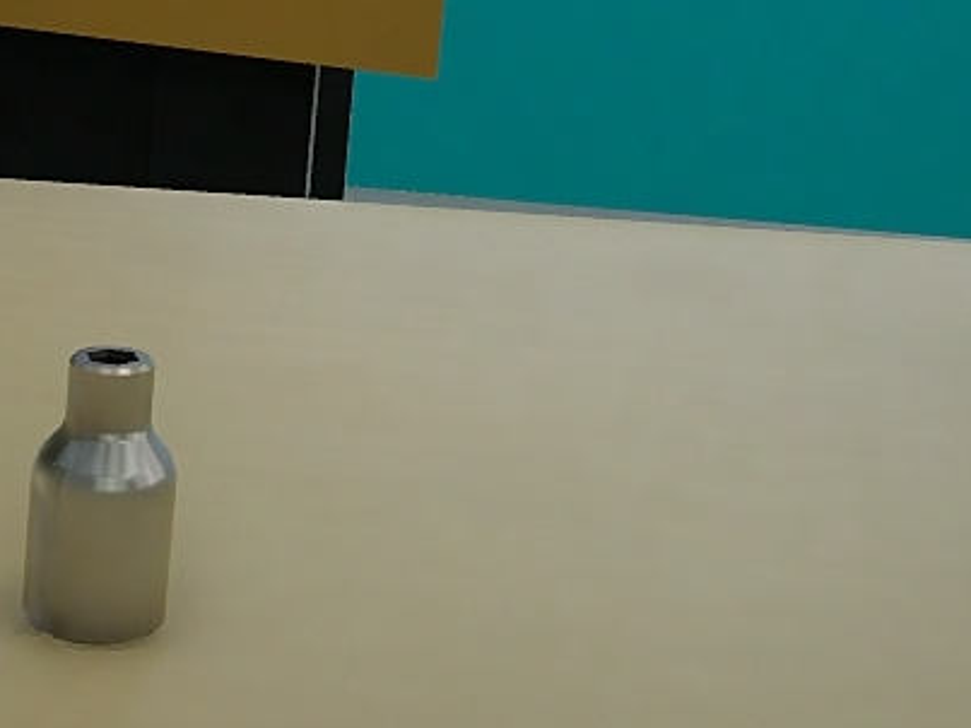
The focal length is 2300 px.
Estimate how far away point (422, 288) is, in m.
0.303
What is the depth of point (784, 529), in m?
0.225
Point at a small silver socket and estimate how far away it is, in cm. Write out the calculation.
Pixel: (119, 591)
Edge pixels: (89, 643), (114, 345)
Size in the image = √((114 − 89)² + (643 − 345)²) = 299 px
Actual size ≈ 2.4 cm
Depth = focal length × actual size ÷ size in the image = 2300 × 2.4 ÷ 299 = 18.5 cm
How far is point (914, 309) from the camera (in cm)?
30.9
